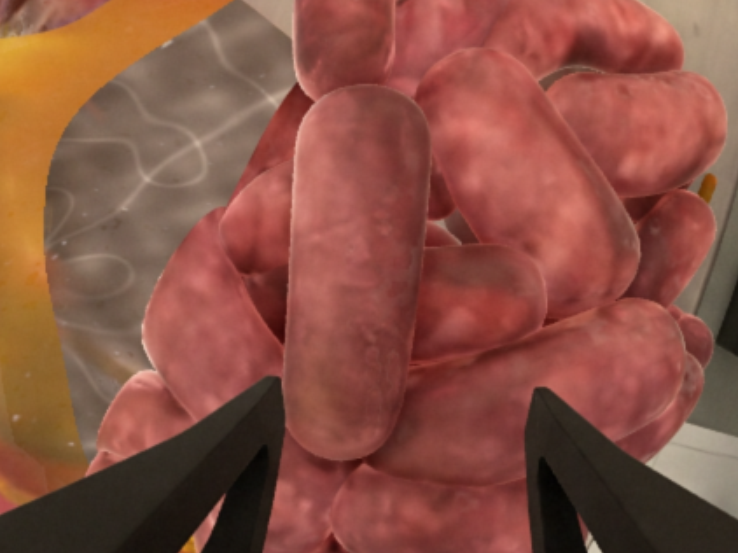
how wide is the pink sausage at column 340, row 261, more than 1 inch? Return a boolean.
True

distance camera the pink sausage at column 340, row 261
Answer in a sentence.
The pink sausage at column 340, row 261 lies at roughly 5.8 inches from the camera.

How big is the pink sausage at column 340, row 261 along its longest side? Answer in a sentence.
The object referred to as the pink sausage at column 340, row 261 is roughly 4.1 inches long.

